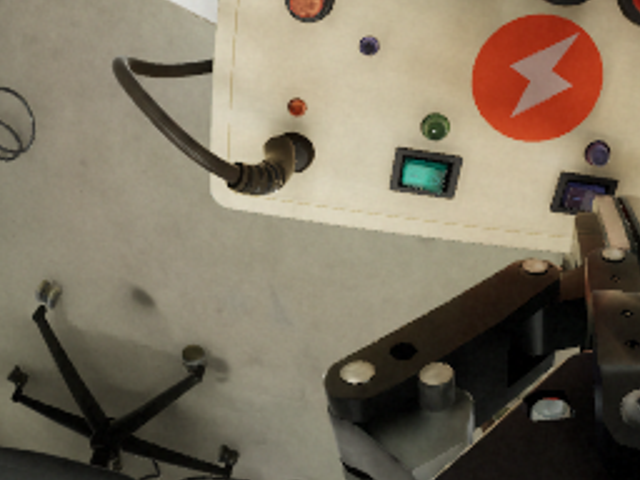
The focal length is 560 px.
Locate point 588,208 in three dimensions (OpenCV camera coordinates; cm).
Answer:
(8.7, -0.9, 16.6)

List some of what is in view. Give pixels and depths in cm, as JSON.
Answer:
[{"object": "wooden busy board", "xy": [408, 53], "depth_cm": 15.0}, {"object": "black cable plug", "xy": [271, 173], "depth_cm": 14.7}]

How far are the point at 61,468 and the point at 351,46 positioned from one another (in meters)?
1.19

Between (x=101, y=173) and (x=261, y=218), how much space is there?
1.171 ft

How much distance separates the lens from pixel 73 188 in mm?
1148

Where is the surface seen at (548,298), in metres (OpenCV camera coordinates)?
(0.046, 0.013, 0.108)

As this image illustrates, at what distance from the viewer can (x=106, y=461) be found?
4.510 feet

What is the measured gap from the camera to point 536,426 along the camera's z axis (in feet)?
0.25

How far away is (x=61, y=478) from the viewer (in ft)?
3.39

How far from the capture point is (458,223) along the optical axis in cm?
18.0

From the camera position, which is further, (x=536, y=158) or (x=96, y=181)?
(x=96, y=181)

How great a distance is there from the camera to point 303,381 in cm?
137.5

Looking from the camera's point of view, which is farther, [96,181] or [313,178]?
[96,181]

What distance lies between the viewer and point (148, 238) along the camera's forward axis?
118.9 cm

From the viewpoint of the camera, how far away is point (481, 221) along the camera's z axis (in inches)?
7.02

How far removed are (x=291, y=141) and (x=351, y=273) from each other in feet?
3.29

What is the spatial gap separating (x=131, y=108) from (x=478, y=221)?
0.97 metres
